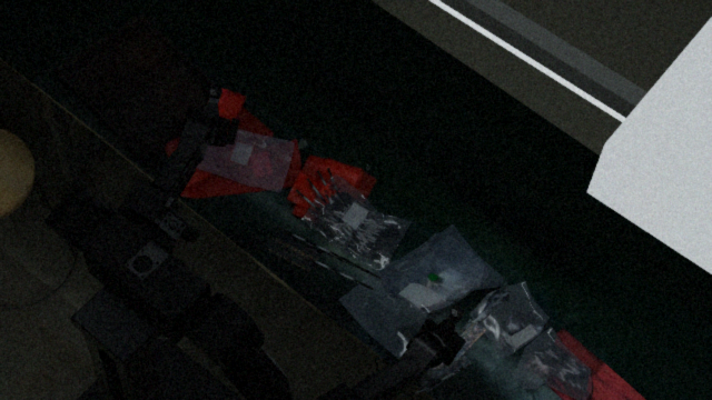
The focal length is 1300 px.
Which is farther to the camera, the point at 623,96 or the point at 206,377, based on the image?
the point at 206,377

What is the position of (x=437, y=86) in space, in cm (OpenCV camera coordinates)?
(22.3, -31.1, 353.8)

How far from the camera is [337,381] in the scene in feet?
12.795

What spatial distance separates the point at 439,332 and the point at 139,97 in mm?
1098

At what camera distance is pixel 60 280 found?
4.036 metres

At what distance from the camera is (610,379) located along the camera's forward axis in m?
3.102

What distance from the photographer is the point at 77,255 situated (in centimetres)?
408.4

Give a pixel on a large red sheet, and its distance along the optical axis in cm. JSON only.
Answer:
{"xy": [203, 187], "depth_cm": 334.0}

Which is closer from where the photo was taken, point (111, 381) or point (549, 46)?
point (549, 46)

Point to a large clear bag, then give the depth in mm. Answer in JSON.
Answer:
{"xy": [411, 285], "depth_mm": 3166}

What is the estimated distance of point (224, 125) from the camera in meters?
3.265

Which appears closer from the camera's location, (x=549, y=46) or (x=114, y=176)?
(x=549, y=46)

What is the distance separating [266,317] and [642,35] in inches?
67.95

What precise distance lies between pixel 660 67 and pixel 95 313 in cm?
255.8

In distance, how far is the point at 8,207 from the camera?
12.075ft

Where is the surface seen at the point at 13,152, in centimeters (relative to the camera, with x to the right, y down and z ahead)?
(-99.5, -13.8, 377.4)

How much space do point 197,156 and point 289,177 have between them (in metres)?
0.307

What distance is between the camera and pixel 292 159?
3.394 meters

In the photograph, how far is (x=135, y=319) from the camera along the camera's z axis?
2693 mm

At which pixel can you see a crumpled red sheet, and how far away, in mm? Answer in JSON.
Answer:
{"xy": [350, 175], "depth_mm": 3339}
